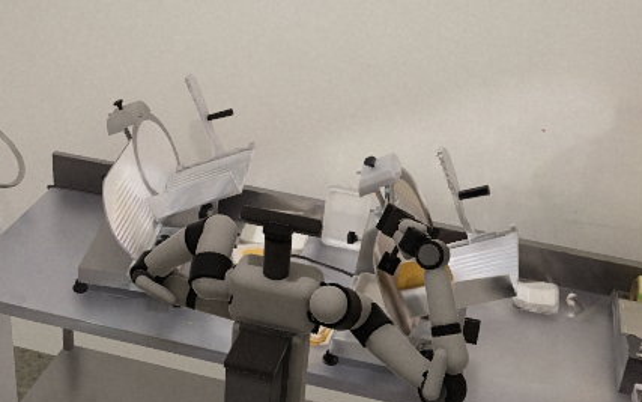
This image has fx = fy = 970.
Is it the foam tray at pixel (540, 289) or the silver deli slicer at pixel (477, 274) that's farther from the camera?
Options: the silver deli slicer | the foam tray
the foam tray
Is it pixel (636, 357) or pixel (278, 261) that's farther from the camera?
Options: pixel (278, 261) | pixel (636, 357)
pixel (636, 357)
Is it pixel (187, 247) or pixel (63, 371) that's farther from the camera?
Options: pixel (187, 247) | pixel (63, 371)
pixel (63, 371)
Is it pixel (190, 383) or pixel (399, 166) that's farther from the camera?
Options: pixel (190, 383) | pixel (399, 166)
pixel (190, 383)
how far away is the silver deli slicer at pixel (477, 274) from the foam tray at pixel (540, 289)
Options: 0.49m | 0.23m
0.49m
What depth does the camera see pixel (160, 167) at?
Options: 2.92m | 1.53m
2.92m
